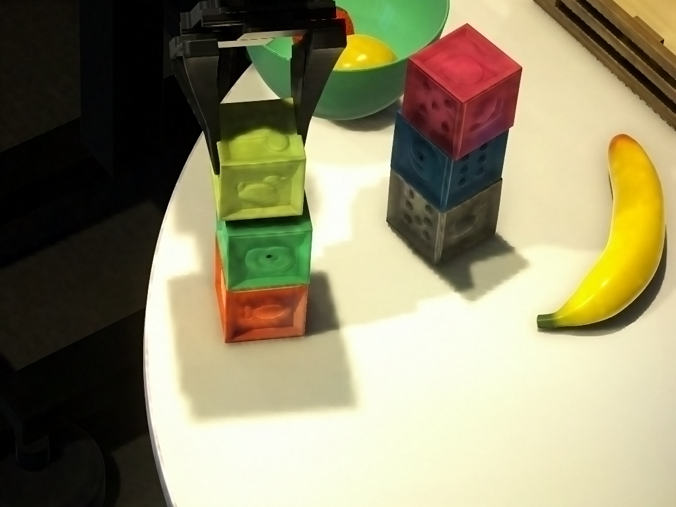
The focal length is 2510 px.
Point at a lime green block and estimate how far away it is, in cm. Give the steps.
Position in the image: (255, 131)
Endpoints: (252, 101), (262, 217)
Size in the image = sqrt((262 - 252)**2 + (217 - 101)**2) = 116 px
Physical size ~ 7.3 cm
Distance = focal length * physical size / size in the image = 2510 * 7.3 / 116 = 158.0 cm
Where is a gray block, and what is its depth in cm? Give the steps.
Position in the image: (410, 221)
Endpoints: (386, 214), (496, 224)
Size in the image = sqrt((496 - 386)**2 + (224 - 214)**2) = 110 px
Physical size ~ 7.6 cm
Distance = focal length * physical size / size in the image = 2510 * 7.6 / 110 = 173.4 cm
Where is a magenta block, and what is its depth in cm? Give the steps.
Position in the image: (471, 88)
Endpoints: (424, 134), (497, 47)
Size in the image = sqrt((497 - 424)**2 + (134 - 47)**2) = 114 px
Physical size ~ 7.5 cm
Distance = focal length * physical size / size in the image = 2510 * 7.5 / 114 = 165.1 cm
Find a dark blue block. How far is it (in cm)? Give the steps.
Position in the image: (457, 179)
Endpoints: (391, 154), (501, 175)
Size in the image = sqrt((501 - 391)**2 + (175 - 154)**2) = 112 px
Physical size ~ 7.6 cm
Distance = focal length * physical size / size in the image = 2510 * 7.6 / 112 = 170.3 cm
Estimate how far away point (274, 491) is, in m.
1.573
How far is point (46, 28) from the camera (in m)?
2.920
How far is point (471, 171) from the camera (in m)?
1.667
